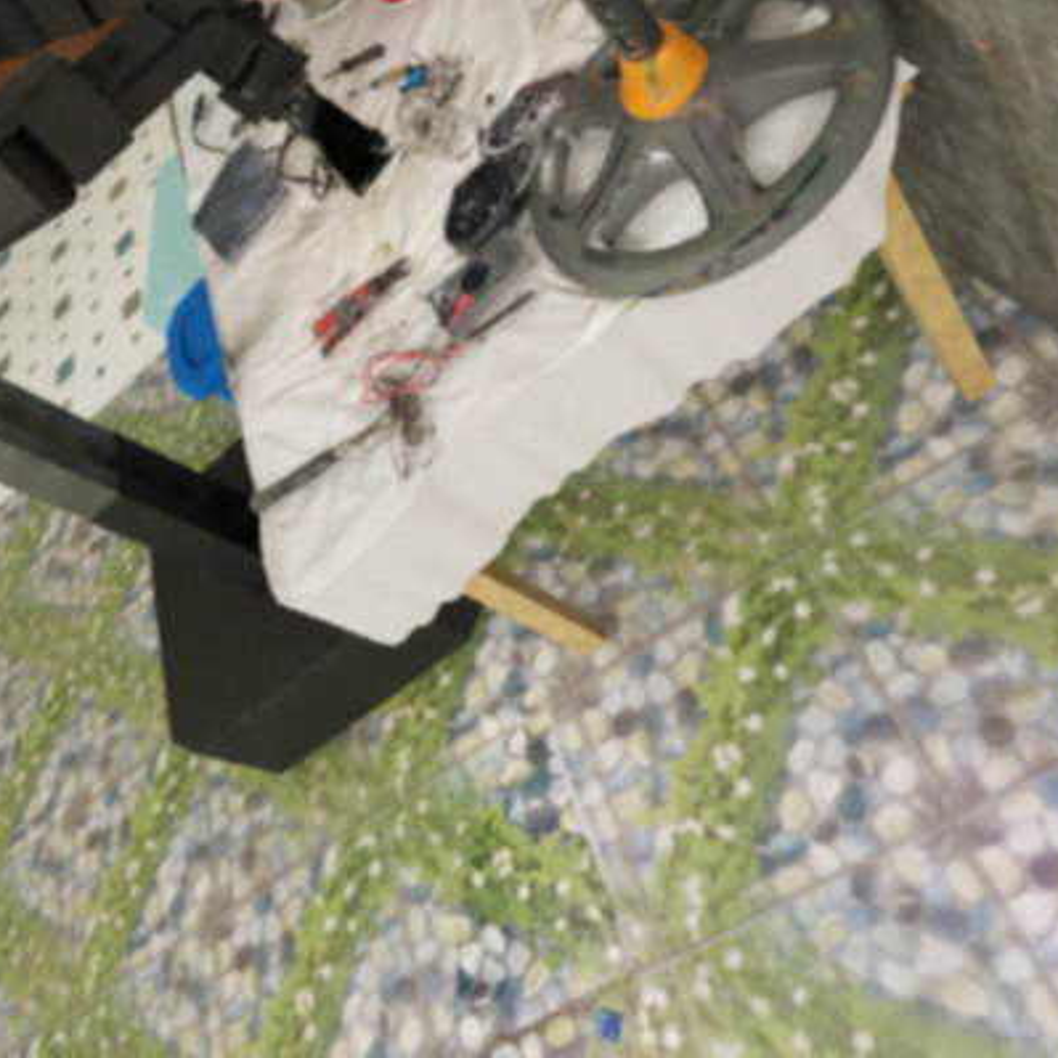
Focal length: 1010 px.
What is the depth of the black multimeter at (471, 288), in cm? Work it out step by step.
Actual size ≈ 13.1 cm
Edge pixels: (437, 320), (522, 243)
Size in the image = sqrt((522 - 437)^2 + (320 - 243)^2) = 115 px
Depth = focal length * actual size / size in the image = 1010 * 13.1 / 115 = 115.1 cm
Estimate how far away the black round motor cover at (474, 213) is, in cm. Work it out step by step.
Actual size ≈ 11.9 cm
Edge pixels: (445, 239), (516, 177)
Size in the image = sqrt((516 - 445)^2 + (239 - 177)^2) = 94 px
Depth = focal length * actual size / size in the image = 1010 * 11.9 / 94 = 127.9 cm
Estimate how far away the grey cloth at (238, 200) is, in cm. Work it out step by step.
Actual size ≈ 15.5 cm
Edge pixels: (206, 238), (270, 164)
Size in the image = sqrt((270 - 206)^2 + (238 - 164)^2) = 98 px
Depth = focal length * actual size / size in the image = 1010 * 15.5 / 98 = 159.7 cm
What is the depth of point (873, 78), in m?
0.933
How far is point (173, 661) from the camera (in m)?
1.930
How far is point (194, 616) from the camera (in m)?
1.945
